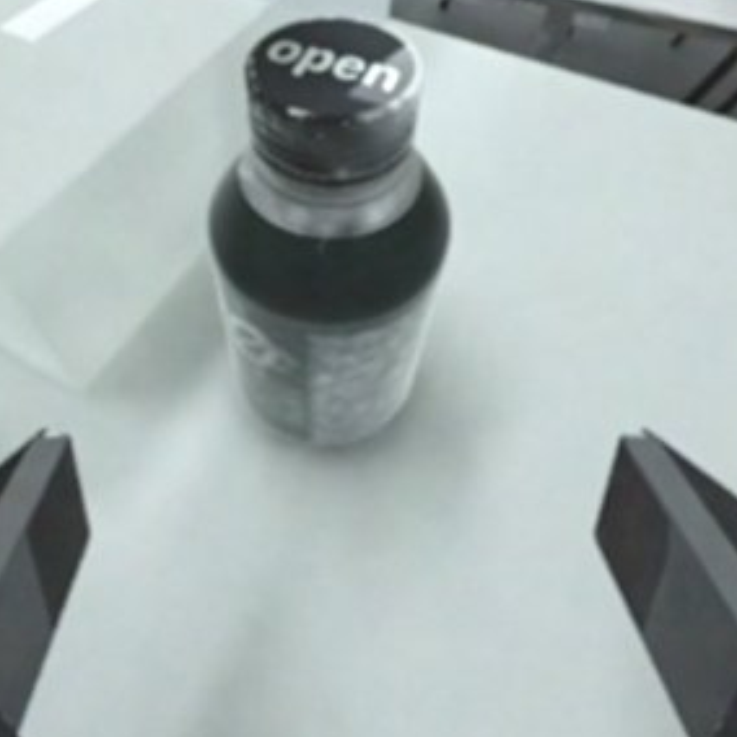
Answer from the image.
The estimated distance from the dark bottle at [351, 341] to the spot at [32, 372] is 141mm.
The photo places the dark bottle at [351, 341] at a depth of 152mm.
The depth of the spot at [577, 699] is 200mm.
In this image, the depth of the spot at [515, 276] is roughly 259mm.
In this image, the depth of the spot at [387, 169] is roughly 123mm.
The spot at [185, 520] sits 208mm from the camera.
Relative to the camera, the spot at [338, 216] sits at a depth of 128mm.
